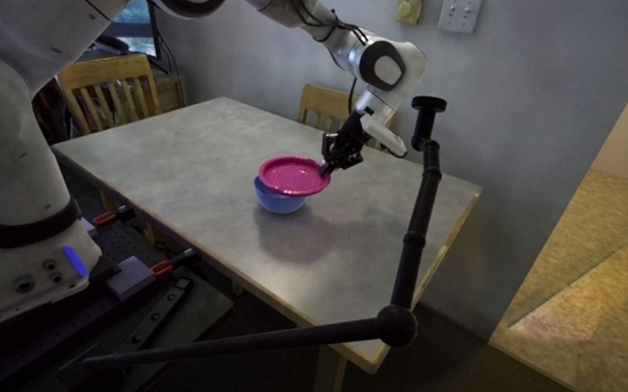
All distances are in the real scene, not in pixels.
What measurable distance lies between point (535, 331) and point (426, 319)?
48.9 centimetres

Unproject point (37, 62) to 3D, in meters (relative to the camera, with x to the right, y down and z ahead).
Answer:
(-0.401, -0.194, 0.495)

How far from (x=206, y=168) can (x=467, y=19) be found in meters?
0.917

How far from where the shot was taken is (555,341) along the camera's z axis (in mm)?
1522

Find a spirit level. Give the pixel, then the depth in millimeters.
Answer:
(187, 285), 695 millimeters

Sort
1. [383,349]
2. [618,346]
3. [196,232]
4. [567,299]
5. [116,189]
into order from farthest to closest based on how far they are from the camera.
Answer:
[567,299] > [618,346] > [116,189] > [196,232] > [383,349]

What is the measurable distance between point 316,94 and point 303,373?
110.3cm

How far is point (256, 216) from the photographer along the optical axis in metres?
0.890

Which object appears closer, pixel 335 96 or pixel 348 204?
pixel 348 204

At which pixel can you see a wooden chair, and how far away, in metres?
(91, 72), 1.519 metres

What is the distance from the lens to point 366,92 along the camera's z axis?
2.591 feet

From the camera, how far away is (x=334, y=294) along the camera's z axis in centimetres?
69.4

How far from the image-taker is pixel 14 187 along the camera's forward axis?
0.503 metres

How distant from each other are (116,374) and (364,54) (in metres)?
0.709

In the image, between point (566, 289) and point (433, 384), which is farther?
point (566, 289)

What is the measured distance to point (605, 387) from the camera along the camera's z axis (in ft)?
4.477

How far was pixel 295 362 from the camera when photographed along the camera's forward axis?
1.358m

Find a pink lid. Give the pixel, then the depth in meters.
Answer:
[286,177], 0.846 meters

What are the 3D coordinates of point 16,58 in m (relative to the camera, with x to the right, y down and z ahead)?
(-0.422, -0.195, 0.484)

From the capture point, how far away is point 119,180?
98.2 cm
